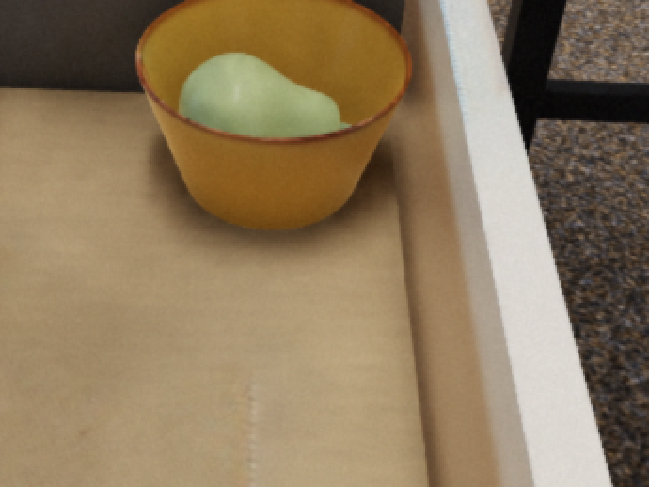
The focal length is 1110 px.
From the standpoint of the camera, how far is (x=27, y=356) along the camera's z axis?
0.307 meters

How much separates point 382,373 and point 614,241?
0.785m

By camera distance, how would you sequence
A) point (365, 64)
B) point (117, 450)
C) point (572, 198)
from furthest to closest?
point (572, 198), point (365, 64), point (117, 450)

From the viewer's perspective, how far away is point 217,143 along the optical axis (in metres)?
0.314

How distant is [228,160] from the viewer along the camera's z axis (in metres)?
0.320

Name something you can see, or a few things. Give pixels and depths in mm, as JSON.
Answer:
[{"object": "amber orange container", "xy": [232, 19], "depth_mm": 370}]

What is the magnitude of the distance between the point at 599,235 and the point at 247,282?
2.540 feet

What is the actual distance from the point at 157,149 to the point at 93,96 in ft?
0.127

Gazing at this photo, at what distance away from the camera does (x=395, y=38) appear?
352mm

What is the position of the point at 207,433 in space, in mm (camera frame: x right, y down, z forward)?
(-31, 50, 290)

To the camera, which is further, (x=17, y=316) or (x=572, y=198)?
(x=572, y=198)

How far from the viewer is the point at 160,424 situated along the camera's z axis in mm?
291

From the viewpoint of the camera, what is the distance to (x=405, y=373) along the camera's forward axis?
30.9 centimetres

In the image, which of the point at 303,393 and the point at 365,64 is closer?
the point at 303,393

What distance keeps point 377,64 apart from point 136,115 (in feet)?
0.294

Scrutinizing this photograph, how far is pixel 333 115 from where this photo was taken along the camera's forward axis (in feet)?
1.152

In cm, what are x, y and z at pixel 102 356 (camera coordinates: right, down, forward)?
(-6.2, 3.2, 30.8)

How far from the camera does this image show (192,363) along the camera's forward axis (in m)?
0.308
